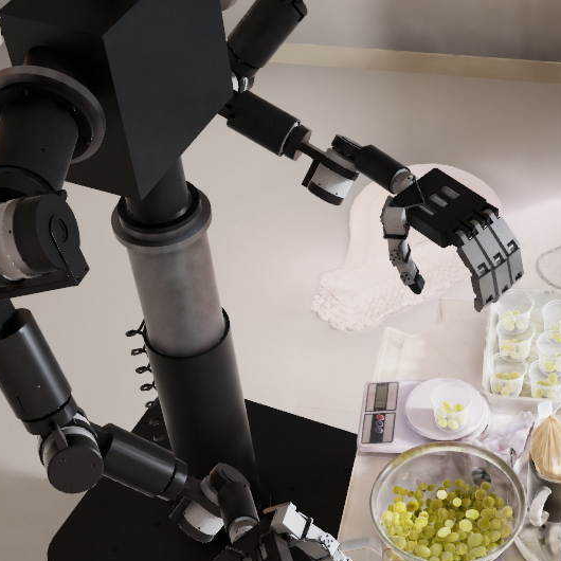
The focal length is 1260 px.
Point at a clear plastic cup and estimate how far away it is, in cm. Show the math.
Pixel: (462, 394)
Edges: (450, 382), (450, 432)
Span in pixels = 432 - 382 = 50 px
Real span ~ 9.1 cm
Depth = focal length * real span / span in pixels = 1260 * 9.1 / 50 = 229.3 cm
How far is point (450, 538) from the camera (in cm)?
207.8
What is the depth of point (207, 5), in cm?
186.3
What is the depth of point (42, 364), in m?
1.630
